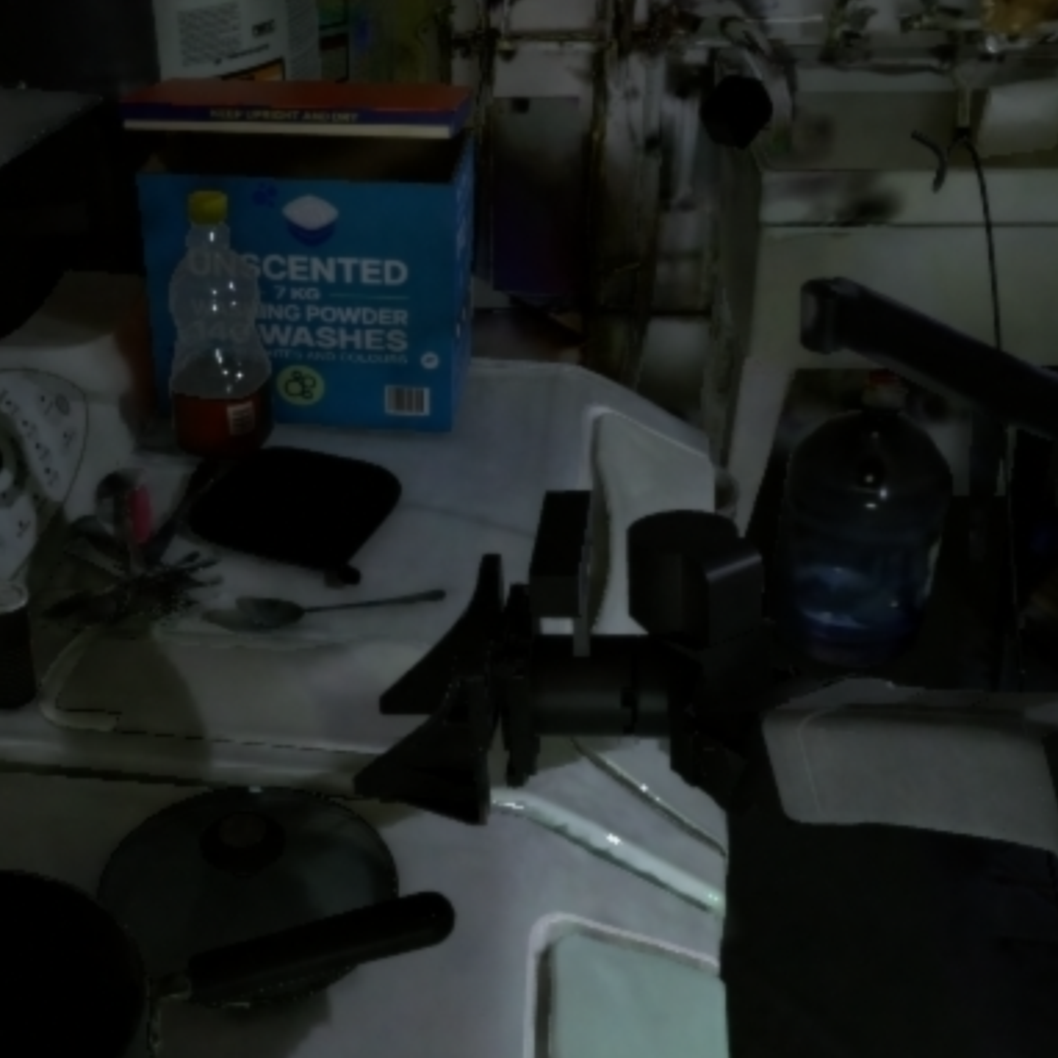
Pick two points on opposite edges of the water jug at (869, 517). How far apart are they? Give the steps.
Actual span ≈ 26.0 cm
Edges: (781, 503), (943, 530)
Span in the image = √((943 - 781)² + (530 - 503)²) = 164 px
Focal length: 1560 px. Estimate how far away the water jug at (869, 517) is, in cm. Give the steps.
Distance from the camera = focal length × actual span / span in the image = 1560 × 26.0 / 164 = 247.3 cm
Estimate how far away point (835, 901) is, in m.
2.202
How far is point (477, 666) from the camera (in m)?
0.799
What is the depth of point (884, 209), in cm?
219.1
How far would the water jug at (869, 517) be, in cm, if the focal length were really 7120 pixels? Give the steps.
Distance from the camera = focal length × actual span / span in the image = 7120 × 26.0 / 164 = 1128.8 cm
